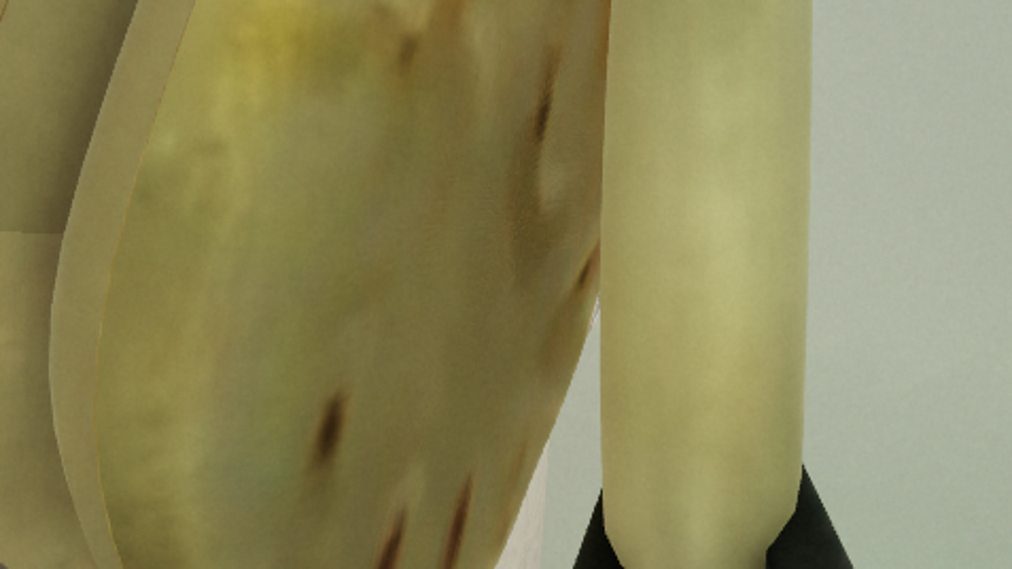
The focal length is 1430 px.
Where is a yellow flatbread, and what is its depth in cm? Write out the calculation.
Position in the image: (724, 149)
Opposite edges: (604, 142), (810, 146)
Apparent size = √((810 - 604)² + (146 - 142)²) = 206 px
Actual size ≈ 1.5 cm
Distance from the camera = focal length × actual size / apparent size = 1430 × 1.5 / 206 = 10.4 cm
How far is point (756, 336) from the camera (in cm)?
9.7
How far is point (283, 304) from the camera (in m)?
0.105
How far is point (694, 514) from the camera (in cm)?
9.9
